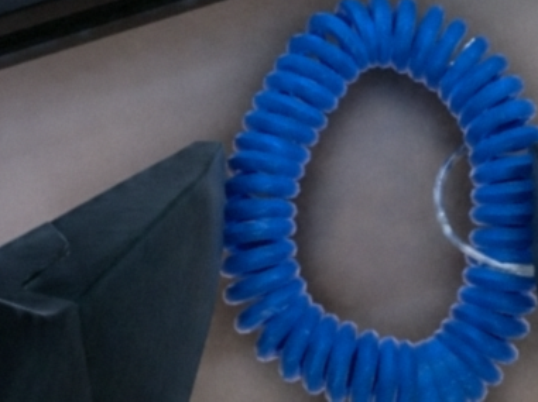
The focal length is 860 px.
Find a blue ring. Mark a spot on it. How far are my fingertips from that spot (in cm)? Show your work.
Where the fingertips would meet: at (376, 181), depth ≈ 11.7 cm
Blue ring: at (500, 265), depth ≈ 11.1 cm
Ahead = object depth - fingertip depth = 11.1 - 11.7 = -0.6 cm
Right of the fingertips ≈ 1.6 cm
Down from the fingertips ≈ 1.1 cm
Straight-line distance = sqrt(ahead^2 + right^2 + down^2) = sqrt((-0.6)^2 + 1.6^2 + 1.1^2) = 2.0 cm
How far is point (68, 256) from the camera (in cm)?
7.5
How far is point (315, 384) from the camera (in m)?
0.111
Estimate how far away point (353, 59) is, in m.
0.120
